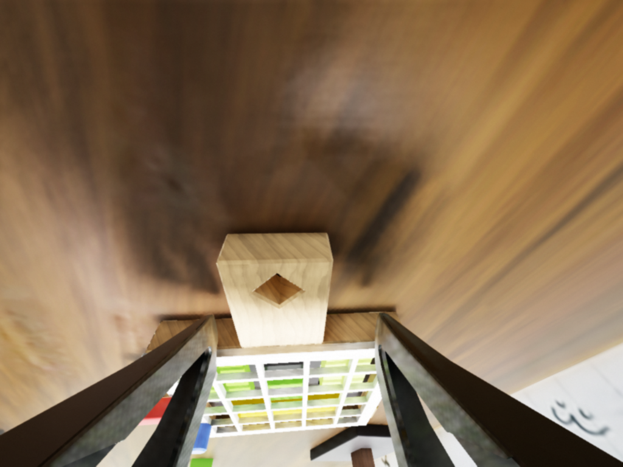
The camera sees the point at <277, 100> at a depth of 6.4 cm.
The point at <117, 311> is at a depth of 11.3 cm.
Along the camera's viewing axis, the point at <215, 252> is 9.5 cm out.
